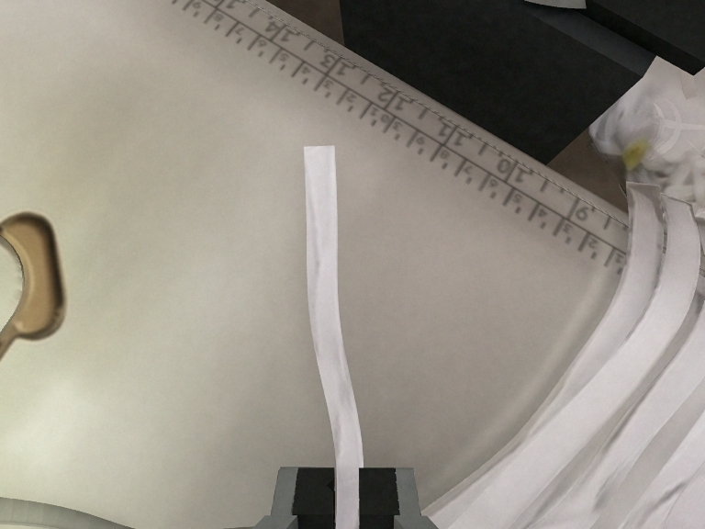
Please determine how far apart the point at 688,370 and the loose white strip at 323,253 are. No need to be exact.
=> The point at 688,370 and the loose white strip at 323,253 are 12 cm apart.
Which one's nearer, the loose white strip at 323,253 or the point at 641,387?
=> Between the loose white strip at 323,253 and the point at 641,387, the lens is nearest to the loose white strip at 323,253.
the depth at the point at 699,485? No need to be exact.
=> From the look of it, the point at 699,485 is 16 cm from the camera.
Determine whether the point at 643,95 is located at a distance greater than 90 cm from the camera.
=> No.
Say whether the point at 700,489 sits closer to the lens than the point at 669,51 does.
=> Yes.
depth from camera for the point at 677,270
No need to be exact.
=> The estimated depth of the point at 677,270 from the camera is 17 cm.
